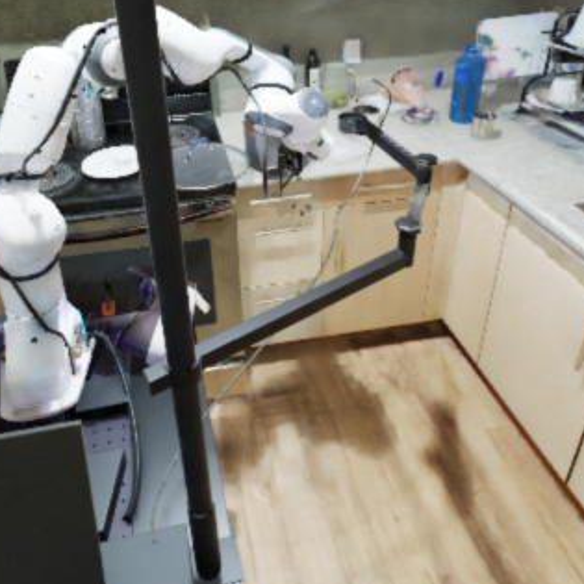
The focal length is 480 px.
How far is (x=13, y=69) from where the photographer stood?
1.46 metres

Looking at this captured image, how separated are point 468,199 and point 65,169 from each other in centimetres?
135.4

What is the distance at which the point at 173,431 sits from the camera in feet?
3.21

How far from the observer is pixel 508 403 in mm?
1887

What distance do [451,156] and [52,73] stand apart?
131.0 centimetres

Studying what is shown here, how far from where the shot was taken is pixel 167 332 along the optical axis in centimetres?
51.3

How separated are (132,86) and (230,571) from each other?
72.1 cm

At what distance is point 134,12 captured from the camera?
0.29 metres

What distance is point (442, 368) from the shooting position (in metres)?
2.15

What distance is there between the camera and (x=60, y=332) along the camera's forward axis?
91.3 centimetres

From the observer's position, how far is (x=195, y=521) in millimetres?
728

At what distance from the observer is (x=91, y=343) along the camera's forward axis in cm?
102.1

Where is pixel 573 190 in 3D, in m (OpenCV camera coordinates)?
(0.765, -0.315, 1.467)

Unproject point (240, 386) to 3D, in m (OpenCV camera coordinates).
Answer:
(-0.213, 0.296, 1.932)

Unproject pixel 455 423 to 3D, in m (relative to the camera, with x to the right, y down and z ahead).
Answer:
(0.518, 0.380, 1.988)

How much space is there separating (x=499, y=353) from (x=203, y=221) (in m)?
1.07
